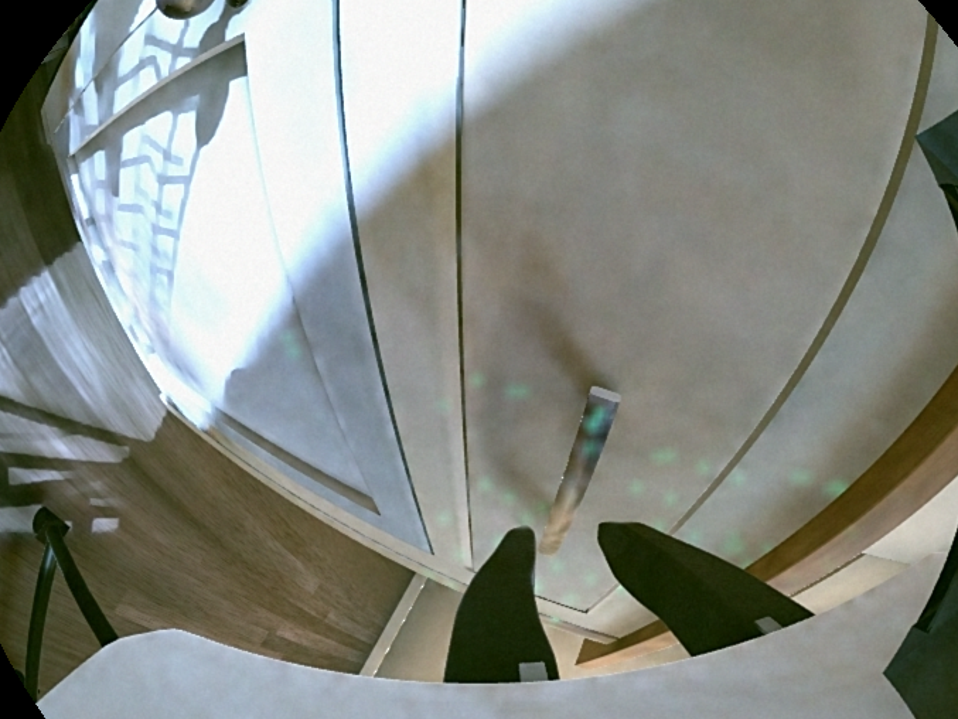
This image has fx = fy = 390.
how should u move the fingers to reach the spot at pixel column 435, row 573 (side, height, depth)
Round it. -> Left by 9 centimetres, down by 16 centimetres and forward by 27 centimetres.
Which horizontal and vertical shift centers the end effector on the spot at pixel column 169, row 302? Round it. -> Left by 36 centimetres and up by 14 centimetres.
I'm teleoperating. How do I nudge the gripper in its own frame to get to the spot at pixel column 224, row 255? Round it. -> Left by 20 centimetres, up by 14 centimetres and forward by 6 centimetres.
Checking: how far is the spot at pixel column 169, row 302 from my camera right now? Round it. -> 29 centimetres.
